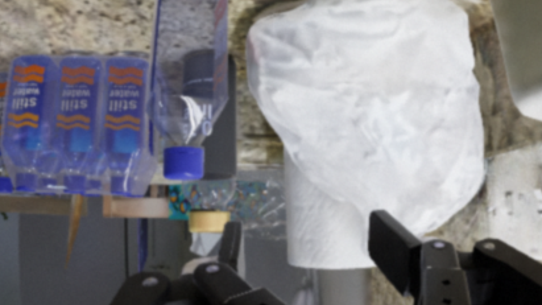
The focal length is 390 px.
| L/R offset from the fingertips to the water bottle located at (191, 114) (metres) | left: 0.06 |
| finger alignment to the spot at (311, 53) (metres) | right: 0.04 / up: 0.08 |
| the white plastic bag located at (364, 90) horizontal side vs hand | right |
